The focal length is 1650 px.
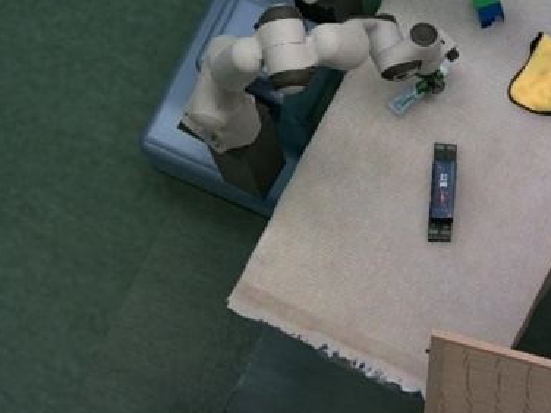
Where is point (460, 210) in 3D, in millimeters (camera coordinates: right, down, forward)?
(497, 10, 4454)

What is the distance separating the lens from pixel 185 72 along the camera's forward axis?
16.844ft

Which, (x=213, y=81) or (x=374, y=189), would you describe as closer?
(x=213, y=81)

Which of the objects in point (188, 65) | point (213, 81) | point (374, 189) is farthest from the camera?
point (188, 65)

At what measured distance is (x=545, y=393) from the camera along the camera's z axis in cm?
367.4

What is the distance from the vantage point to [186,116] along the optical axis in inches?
181.52

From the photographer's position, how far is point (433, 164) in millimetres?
4481

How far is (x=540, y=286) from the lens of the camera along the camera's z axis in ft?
14.341

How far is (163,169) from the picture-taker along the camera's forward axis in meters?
5.190

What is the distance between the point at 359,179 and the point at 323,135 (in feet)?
0.531

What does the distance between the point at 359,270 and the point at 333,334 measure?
0.621ft

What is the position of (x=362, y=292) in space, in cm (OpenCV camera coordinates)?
(23.3, 22.9, 442.2)

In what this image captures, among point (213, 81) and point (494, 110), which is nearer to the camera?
point (213, 81)

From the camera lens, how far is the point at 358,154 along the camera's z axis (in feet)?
14.853

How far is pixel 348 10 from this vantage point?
4824mm

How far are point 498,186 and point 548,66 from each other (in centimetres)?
36.7

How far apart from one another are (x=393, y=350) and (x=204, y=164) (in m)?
0.997
